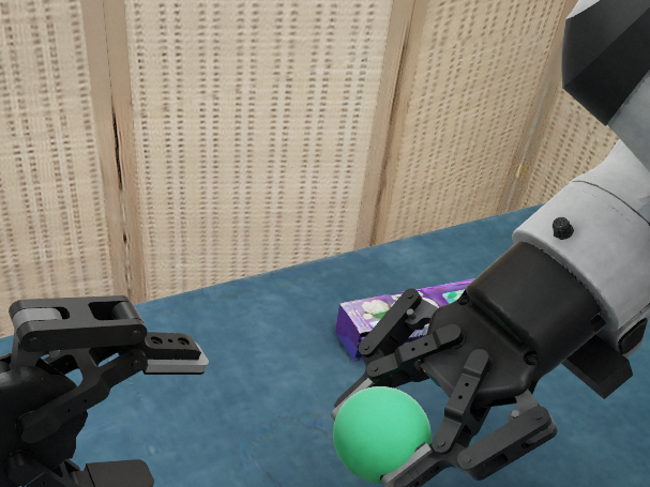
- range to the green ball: 427 millimetres
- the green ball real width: 61 millimetres
